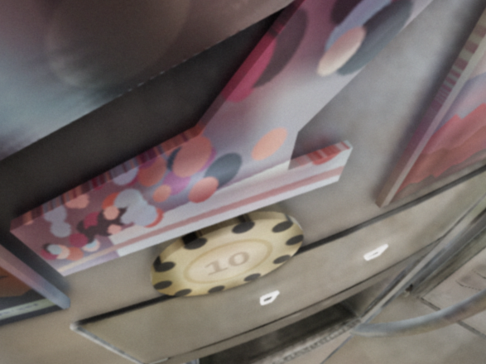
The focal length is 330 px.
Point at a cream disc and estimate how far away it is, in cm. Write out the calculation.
Pixel: (183, 268)
Edges: (151, 280), (301, 228)
Size in the image = √((301 − 151)² + (280 − 228)²) = 159 px
Actual size ≈ 5.8 cm
Depth = focal length × actual size / size in the image = 330 × 5.8 / 159 = 12.0 cm
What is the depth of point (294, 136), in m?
0.080
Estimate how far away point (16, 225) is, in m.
0.076
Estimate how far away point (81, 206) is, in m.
0.076
